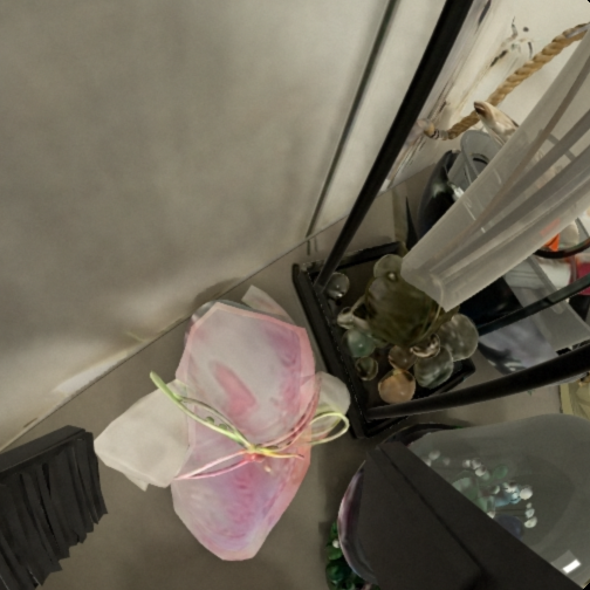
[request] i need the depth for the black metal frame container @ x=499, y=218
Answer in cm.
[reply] 7.3 cm.
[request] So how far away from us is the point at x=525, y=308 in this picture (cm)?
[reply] Somewhere near 12.3 cm.
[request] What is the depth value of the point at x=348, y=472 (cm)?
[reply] 13.5 cm.
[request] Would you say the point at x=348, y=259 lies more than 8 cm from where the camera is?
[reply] Yes
